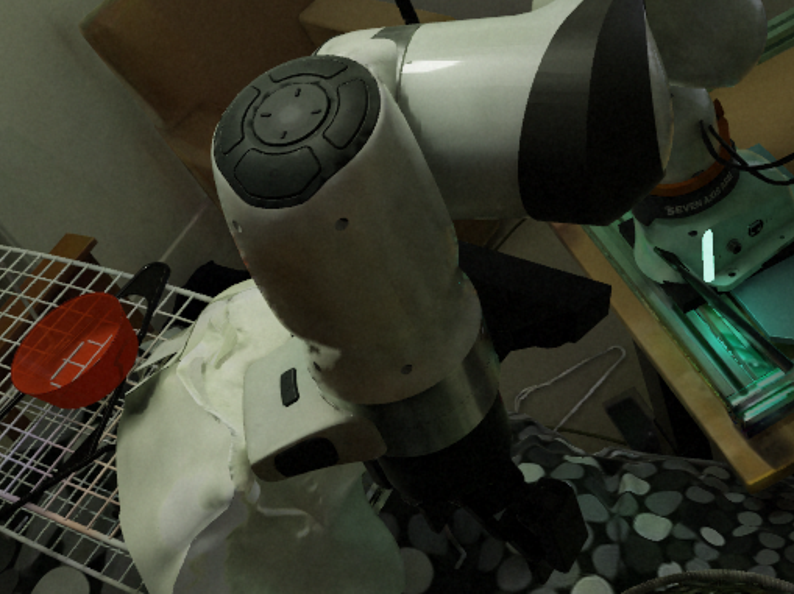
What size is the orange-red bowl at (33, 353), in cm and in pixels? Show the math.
Physical size ≈ 12.0 cm
Edge pixels: (14, 385), (132, 325)
Size in the image = sqrt((132 - 14)^2 + (385 - 325)^2) = 132 px
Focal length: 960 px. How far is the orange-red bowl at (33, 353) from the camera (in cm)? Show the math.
Distance from the camera = focal length * physical size / size in the image = 960 * 12.0 / 132 = 87.3 cm
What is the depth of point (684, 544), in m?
1.03
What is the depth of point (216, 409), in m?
0.75
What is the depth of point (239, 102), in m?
0.37
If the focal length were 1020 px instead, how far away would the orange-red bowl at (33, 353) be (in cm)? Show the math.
Distance from the camera = focal length * physical size / size in the image = 1020 * 12.0 / 132 = 92.7 cm
